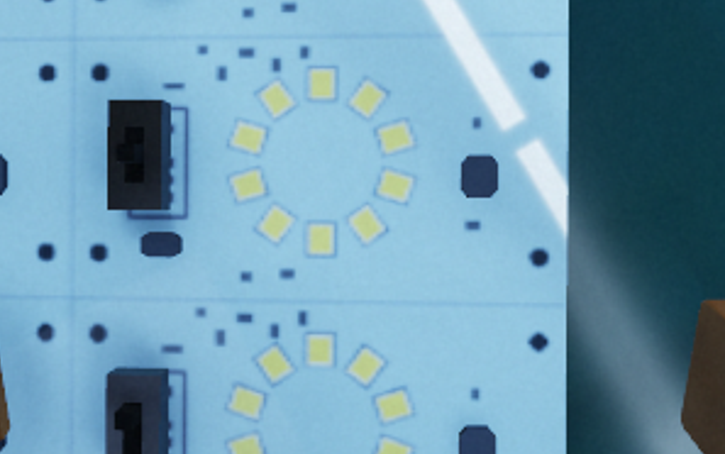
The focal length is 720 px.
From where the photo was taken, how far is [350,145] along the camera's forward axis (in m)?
0.086

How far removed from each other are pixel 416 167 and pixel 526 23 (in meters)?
0.021

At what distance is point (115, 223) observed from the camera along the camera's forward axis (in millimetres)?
87

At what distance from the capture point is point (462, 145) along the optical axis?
0.086 meters

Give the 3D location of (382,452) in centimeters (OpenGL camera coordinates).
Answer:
(0.2, -2.7, -8.7)

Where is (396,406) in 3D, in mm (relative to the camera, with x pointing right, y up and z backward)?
(4, -21, -87)

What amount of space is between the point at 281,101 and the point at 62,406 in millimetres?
46

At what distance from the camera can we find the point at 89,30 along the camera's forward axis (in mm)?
86

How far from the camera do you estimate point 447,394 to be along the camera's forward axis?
87 millimetres

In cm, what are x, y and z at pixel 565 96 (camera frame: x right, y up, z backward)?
(2.4, 1.5, -8.6)

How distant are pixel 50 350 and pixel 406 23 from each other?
2.32 inches

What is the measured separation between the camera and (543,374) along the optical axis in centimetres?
8.7

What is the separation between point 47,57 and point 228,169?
26 mm

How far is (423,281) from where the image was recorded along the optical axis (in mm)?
87

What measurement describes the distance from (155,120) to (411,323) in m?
0.038

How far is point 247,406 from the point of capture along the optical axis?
8.7 centimetres

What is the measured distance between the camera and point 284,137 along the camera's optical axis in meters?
0.086

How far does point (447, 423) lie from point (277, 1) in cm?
5.4
